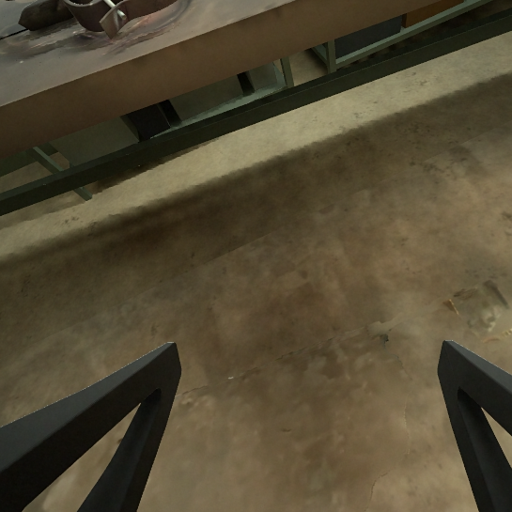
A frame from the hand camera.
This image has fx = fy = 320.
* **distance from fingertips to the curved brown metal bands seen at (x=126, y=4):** 34.5 centimeters
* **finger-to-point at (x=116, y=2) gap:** 36.6 centimeters
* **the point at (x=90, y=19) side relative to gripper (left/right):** left
